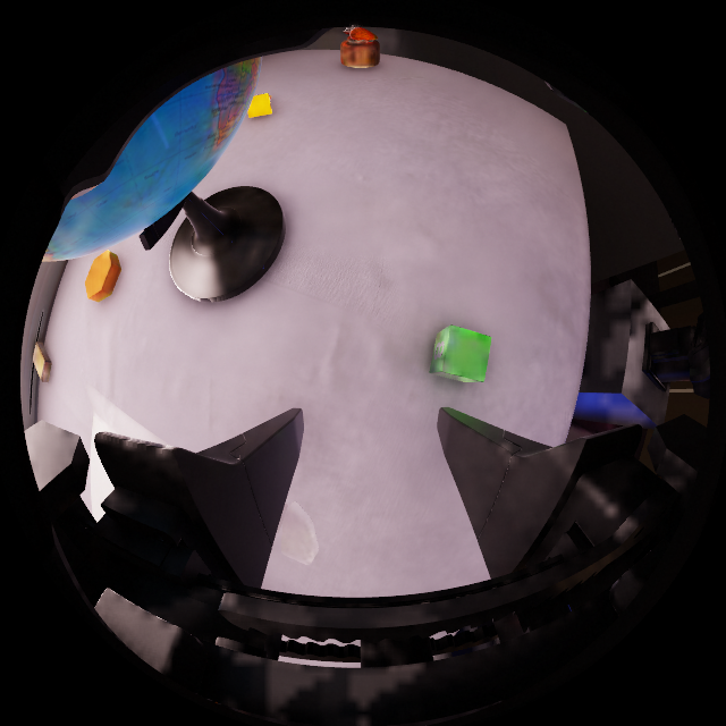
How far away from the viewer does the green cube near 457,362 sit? Judging by eye, the green cube near 457,362 is 13.7 centimeters from the camera.
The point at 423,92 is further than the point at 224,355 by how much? The camera's distance to the point at 423,92 is greater than its distance to the point at 224,355 by 2.6 centimeters.
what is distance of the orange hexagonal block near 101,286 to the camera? Seen from the camera, the orange hexagonal block near 101,286 lies at a depth of 14.9 centimeters.
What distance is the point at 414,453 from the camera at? Judging by eye, the point at 414,453 is 16.0 centimeters from the camera.
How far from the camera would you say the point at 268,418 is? The range from the camera to the point at 268,418 is 16.0 centimeters.
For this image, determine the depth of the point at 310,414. The depth of the point at 310,414 is 16.0 centimeters.
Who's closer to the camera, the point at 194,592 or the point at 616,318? Comparing the point at 194,592 with the point at 616,318, the nearer to the camera is the point at 194,592.
